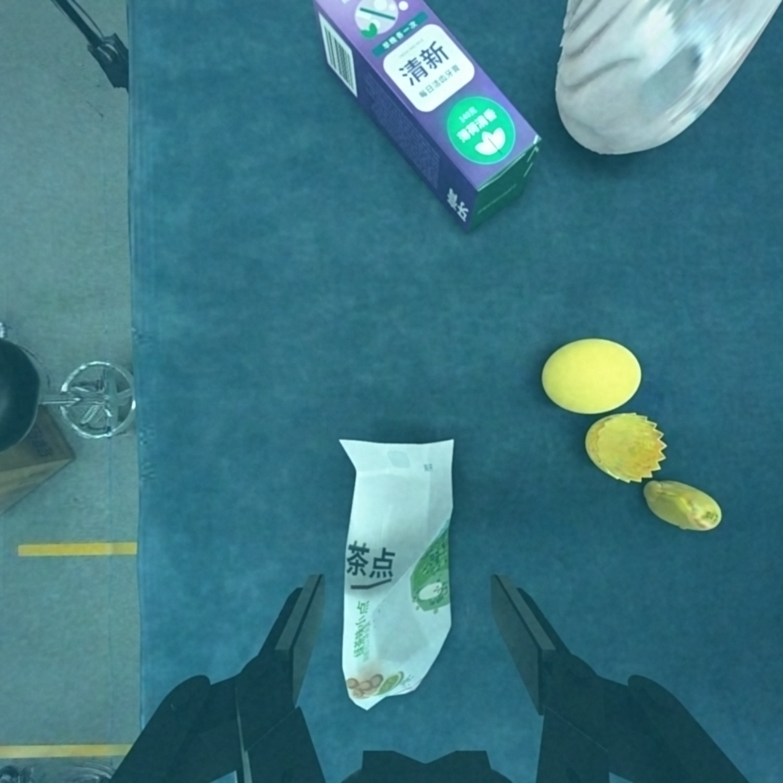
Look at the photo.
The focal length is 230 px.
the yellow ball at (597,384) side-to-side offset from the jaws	Right by 0.115 metres
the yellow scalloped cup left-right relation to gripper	Right
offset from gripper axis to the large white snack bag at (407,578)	Right by 0.002 metres, then down by 0.017 metres
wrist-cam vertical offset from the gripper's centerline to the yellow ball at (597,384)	Up by 0.107 metres
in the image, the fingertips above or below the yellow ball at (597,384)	Below
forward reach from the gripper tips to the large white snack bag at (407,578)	0.024 metres
